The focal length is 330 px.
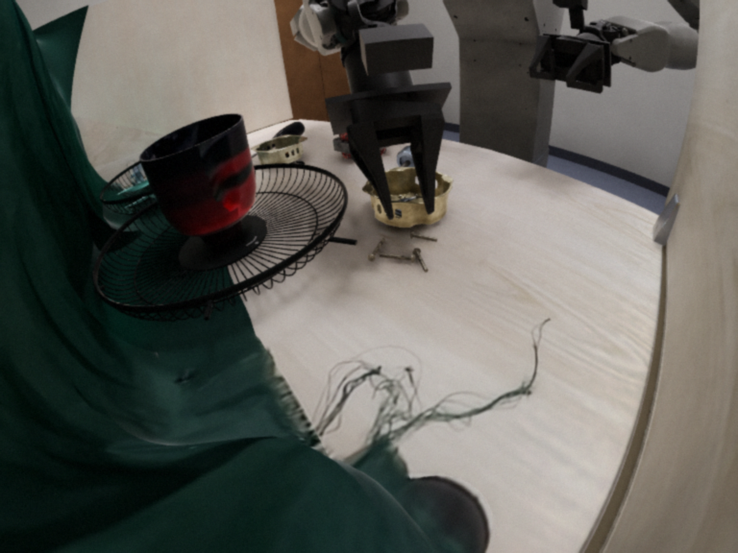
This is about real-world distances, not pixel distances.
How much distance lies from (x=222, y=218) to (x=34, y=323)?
0.657 ft

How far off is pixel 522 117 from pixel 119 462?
745mm

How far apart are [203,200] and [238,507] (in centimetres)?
26.7

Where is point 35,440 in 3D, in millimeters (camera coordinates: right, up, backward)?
(-121, -59, -63)

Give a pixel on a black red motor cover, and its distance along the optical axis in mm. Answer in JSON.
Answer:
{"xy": [221, 191], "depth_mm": 277}

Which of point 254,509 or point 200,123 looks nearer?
point 254,509

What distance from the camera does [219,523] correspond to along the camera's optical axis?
0.211 feet

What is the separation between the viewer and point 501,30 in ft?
1.54

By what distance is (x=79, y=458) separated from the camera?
7.0 centimetres

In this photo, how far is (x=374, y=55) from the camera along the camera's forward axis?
6.51 inches

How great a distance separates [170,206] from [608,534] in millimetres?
409

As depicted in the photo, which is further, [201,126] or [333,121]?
[201,126]

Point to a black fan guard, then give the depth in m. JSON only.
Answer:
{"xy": [201, 252], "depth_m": 0.330}

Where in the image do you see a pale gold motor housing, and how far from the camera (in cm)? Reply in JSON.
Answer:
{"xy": [295, 147], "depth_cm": 52.0}

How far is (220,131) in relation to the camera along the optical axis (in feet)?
1.07

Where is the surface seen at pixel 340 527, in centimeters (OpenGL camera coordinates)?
(-0.9, -7.8, -8.1)

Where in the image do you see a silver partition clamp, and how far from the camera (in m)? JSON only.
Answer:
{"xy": [661, 227], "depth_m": 0.268}

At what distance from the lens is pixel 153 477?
2.85 inches

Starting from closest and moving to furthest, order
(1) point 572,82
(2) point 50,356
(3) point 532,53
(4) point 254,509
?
(4) point 254,509 → (2) point 50,356 → (1) point 572,82 → (3) point 532,53

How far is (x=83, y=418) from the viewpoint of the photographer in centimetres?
10.6

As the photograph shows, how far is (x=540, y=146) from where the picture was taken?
0.63m
